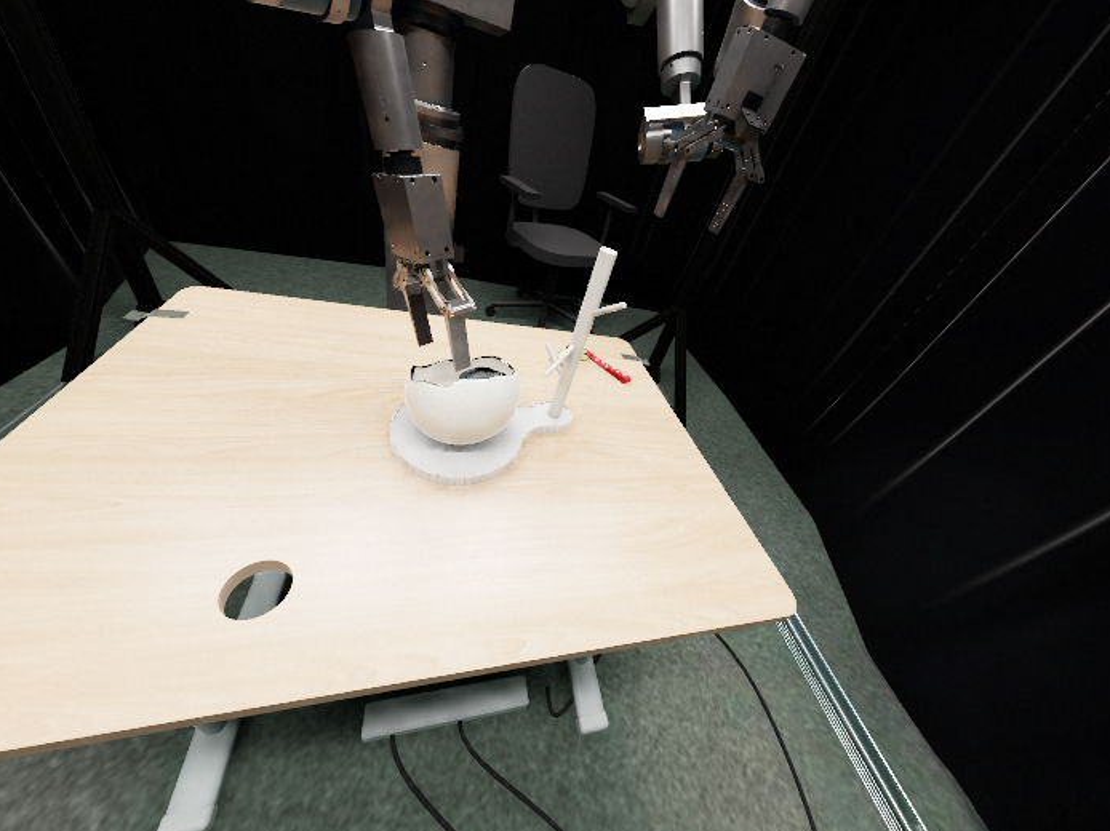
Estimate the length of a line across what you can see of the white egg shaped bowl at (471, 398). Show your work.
True span ≈ 12.9 cm
Edges: (406, 406), (519, 396)
Apparent span = √((519 - 406)² + (406 - 396)²) = 113 px
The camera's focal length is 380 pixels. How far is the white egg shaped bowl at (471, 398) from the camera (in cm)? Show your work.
Distance from the camera = focal length × true span / apparent span = 380 × 12.9 / 113 = 43.4 cm
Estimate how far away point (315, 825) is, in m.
0.628
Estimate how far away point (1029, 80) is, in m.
1.050
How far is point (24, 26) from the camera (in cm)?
90.3
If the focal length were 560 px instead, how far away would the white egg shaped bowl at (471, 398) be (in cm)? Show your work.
Distance from the camera = focal length × true span / apparent span = 560 × 12.9 / 113 = 63.9 cm
